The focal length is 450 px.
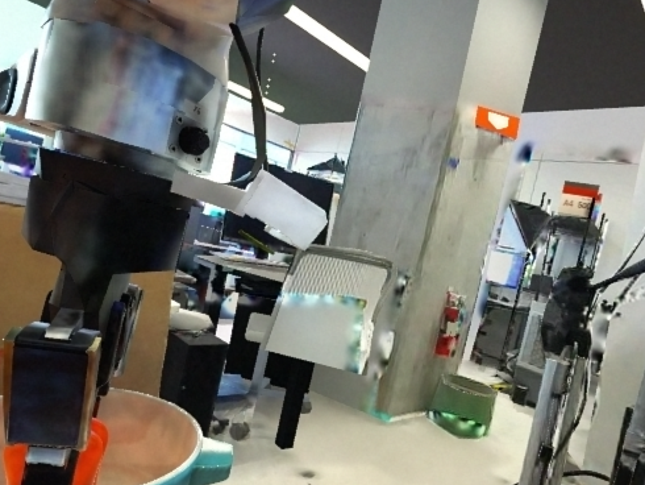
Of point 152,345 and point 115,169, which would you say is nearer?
point 115,169

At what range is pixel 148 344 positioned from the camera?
0.435 meters

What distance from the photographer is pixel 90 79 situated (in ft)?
0.668

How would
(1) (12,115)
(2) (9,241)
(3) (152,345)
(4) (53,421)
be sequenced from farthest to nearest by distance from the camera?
(3) (152,345) → (2) (9,241) → (1) (12,115) → (4) (53,421)

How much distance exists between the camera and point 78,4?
8.10 inches

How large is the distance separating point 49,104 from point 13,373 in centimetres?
11.4

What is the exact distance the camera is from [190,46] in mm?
217

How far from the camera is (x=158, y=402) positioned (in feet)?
0.993

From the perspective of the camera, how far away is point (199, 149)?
221 mm

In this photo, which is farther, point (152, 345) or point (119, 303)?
point (152, 345)

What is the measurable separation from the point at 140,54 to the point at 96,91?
0.080 ft

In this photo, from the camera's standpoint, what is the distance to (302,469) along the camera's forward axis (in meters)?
1.823

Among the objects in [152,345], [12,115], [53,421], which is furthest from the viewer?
[152,345]

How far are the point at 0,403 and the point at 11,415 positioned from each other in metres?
0.093

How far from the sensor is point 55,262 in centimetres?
38.8

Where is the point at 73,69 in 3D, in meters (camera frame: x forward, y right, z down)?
(0.205, -0.106, -0.073)

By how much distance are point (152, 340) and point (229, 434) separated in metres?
1.787

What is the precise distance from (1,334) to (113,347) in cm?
19.3

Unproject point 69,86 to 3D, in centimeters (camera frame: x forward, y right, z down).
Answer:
(20.5, -10.8, -6.6)

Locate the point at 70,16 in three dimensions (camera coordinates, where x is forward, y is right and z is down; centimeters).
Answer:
(20.6, -10.6, -9.5)

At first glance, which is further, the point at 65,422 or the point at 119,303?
the point at 119,303

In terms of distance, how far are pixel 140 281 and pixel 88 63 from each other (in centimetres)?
26.5

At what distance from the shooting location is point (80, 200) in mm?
213
